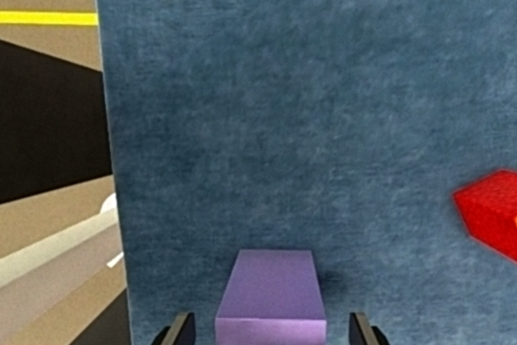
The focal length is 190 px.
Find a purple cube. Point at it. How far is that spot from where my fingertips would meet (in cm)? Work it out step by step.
Where the fingertips would meet: pixel (272, 314), depth ≈ 11.0 cm
Purple cube: pixel (261, 338), depth ≈ 8.5 cm
Ahead = object depth - fingertip depth = 8.5 - 11.0 = -2.5 cm
Right of the fingertips ≈ -0.4 cm
Down from the fingertips ≈ -1.0 cm
Total distance = sqrt(ahead^2 + right^2 + down^2) = sqrt((-2.5)^2 + (-0.4)^2 + (-1.0)^2) = 2.7 cm
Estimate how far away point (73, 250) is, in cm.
33.7
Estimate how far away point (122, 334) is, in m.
0.390
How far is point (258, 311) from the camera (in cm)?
8.8
